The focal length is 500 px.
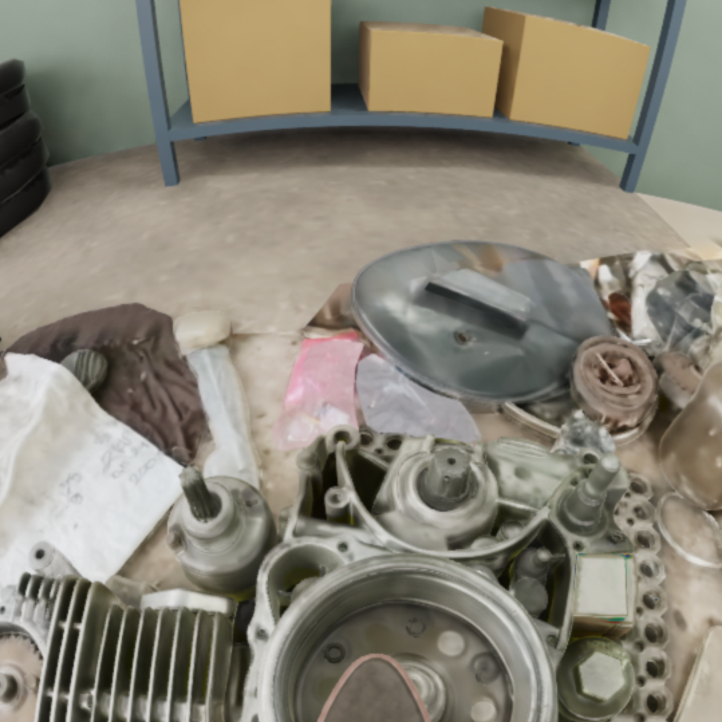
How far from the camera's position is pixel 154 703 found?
180 millimetres

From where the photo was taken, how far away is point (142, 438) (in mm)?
579

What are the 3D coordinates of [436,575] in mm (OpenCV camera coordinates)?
(29, 81, 179)

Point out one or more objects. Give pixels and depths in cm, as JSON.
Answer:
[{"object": "grey engine block", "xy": [401, 541], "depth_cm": 23.8}, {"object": "flat paintbrush", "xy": [363, 711], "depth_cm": 8.9}, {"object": "dark grey round disc", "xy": [517, 296], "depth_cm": 64.8}]

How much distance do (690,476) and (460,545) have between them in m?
0.438

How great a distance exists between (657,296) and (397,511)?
2.125 feet

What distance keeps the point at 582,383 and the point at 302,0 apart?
1007 mm

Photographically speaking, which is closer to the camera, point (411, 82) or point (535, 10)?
point (411, 82)

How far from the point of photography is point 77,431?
0.585m

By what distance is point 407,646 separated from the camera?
184 mm

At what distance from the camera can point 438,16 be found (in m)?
1.314

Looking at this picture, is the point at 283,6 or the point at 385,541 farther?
the point at 283,6

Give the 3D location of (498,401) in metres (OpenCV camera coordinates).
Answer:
(0.174, 0.048, 0.620)

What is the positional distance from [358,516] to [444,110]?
1.176 m

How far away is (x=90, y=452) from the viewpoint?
22.58 inches

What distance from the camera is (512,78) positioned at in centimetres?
112.4

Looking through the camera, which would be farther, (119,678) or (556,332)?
(556,332)

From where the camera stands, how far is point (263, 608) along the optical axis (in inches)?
8.24
